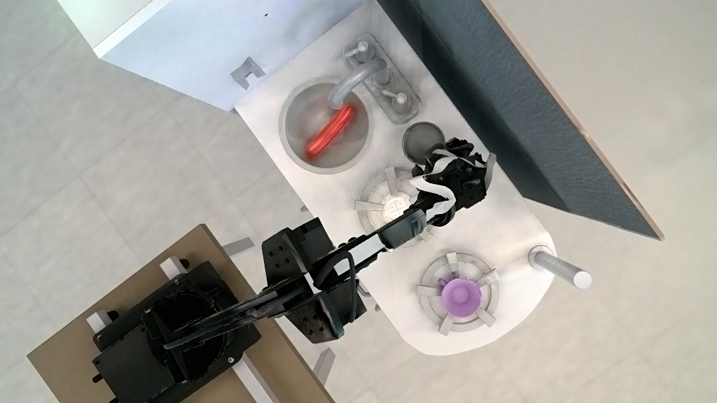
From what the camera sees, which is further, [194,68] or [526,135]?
[526,135]

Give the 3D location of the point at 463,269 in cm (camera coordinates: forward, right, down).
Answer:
(86.2, 17.3, 11.1)

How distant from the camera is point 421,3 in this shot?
0.846 m

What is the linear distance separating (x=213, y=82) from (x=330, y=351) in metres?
0.859

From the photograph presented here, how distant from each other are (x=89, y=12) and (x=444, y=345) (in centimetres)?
68.8

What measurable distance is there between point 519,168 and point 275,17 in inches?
23.99

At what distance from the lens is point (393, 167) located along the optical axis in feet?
2.766

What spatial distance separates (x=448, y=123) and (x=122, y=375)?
60.7cm

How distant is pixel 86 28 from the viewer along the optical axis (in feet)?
1.693

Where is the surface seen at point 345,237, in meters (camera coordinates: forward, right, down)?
(0.878, -0.022, 0.060)

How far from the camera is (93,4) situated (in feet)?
1.689

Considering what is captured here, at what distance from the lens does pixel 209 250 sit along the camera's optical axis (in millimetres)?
797

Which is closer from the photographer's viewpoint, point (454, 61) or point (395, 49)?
point (395, 49)

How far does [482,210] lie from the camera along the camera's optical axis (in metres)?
0.858

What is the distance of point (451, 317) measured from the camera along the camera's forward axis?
84.4cm

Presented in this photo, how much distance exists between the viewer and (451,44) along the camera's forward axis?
84.5 centimetres

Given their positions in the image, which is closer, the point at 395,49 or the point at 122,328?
the point at 122,328
